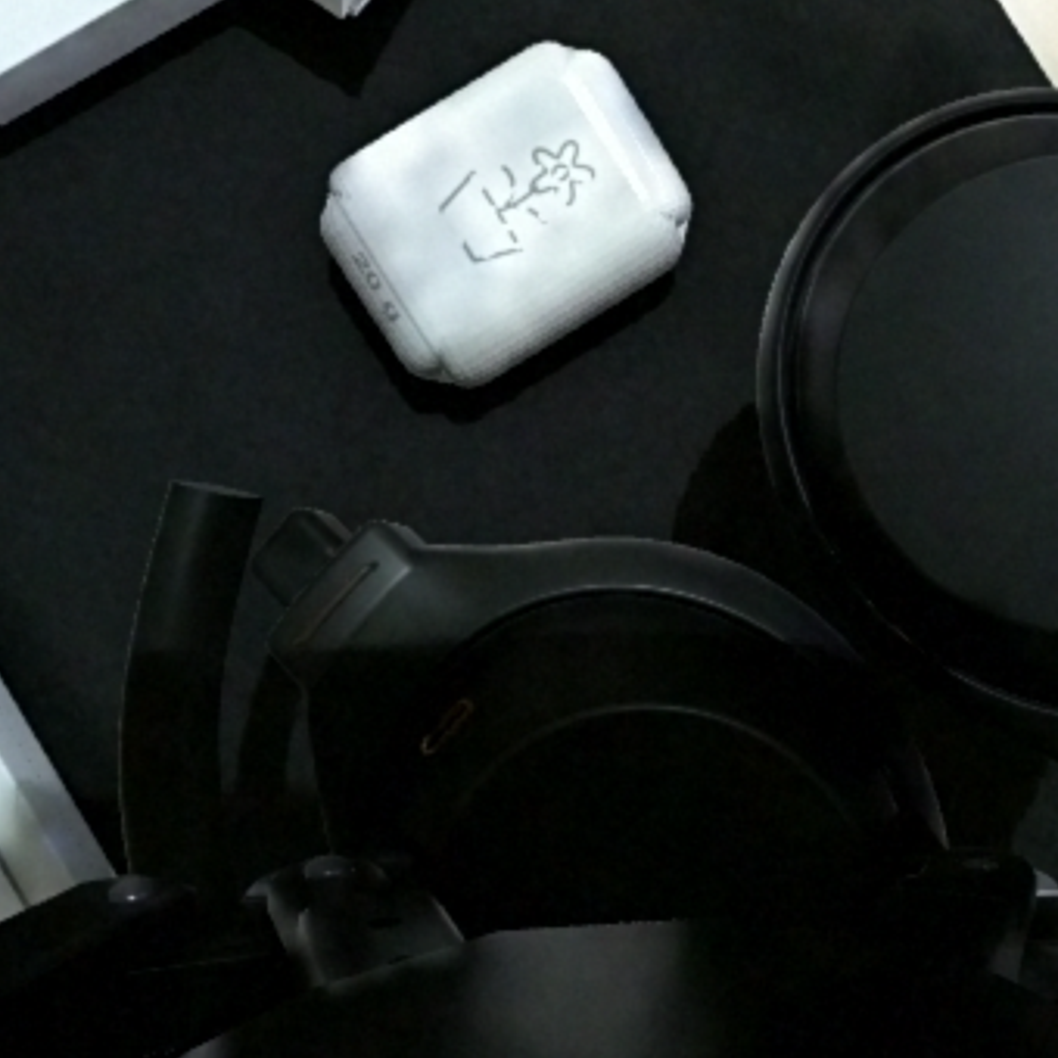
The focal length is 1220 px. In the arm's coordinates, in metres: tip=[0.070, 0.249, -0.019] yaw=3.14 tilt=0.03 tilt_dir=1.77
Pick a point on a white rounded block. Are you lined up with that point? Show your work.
White rounded block: pixel (468, 222)
Spot straight below the gripper: (654, 727)
Gap right in the picture ≈ -0.034 m
Gap up in the picture ≈ 0.101 m
Picture right, in the arm's axes = (cos(yaw), sin(yaw)) = (cos(3.14), sin(3.14)) = (-1.000, 0.002)
Picture up, in the arm's axes = (-sin(yaw), cos(yaw)) = (-0.002, -1.000)
Move = gap right × picture right + gap up × picture up = -0.034 × (-1.000, 0.002) + 0.101 × (-0.002, -1.000) = (0.034, -0.101) m
Goal = tip + move = (0.070, 0.249) + (0.034, -0.101) = (0.104, 0.148) m
Distance to move = √(0.034² + (-0.101)²) = 0.107 m
Lined up (within 0.02 m)? 0.107 ≥ 0.02, so no
